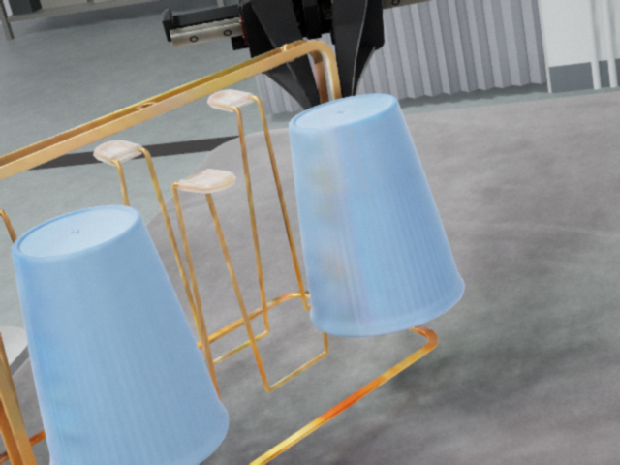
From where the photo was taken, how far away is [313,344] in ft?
2.319

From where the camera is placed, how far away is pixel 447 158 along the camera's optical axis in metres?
0.954

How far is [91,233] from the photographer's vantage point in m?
0.478

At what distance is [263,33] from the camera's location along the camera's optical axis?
658 millimetres

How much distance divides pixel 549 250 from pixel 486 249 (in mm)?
44

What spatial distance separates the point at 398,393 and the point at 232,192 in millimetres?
388

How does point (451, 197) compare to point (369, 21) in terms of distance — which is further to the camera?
point (451, 197)

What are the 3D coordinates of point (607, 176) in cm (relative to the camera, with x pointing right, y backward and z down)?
(22.2, -85.1, -4.2)

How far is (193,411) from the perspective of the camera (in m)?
0.494

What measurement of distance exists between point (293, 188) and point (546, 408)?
41.4 centimetres

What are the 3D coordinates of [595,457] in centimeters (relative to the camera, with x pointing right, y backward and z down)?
(13.7, -54.8, 10.8)

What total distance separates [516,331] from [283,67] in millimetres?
209

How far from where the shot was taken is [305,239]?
22.90 inches

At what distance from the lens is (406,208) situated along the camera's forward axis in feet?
1.840

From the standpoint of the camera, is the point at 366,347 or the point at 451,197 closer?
the point at 366,347

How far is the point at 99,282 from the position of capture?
46.4 cm

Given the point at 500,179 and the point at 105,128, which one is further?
the point at 500,179
